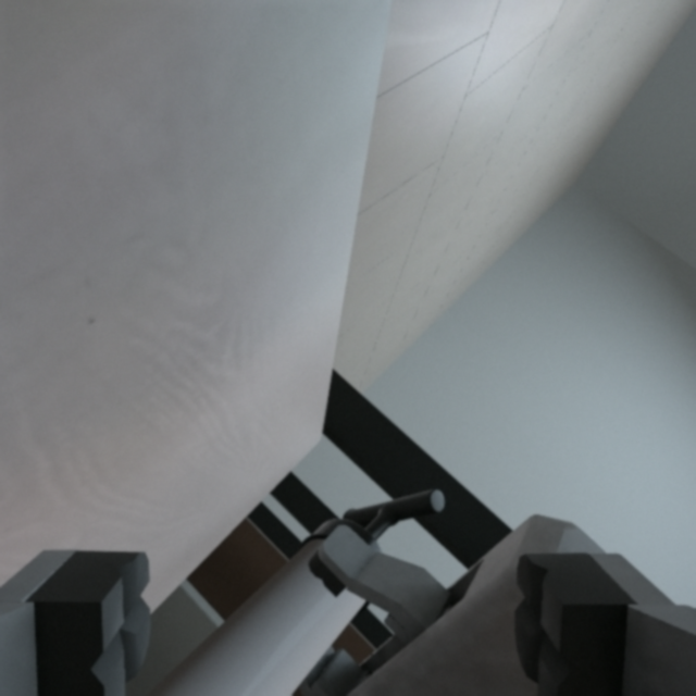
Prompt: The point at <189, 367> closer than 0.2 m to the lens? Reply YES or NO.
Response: NO

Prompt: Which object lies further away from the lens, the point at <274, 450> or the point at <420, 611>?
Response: the point at <274, 450>

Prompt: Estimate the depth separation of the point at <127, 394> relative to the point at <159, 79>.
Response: 0.146 m

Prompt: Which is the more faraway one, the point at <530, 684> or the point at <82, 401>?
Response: the point at <82, 401>

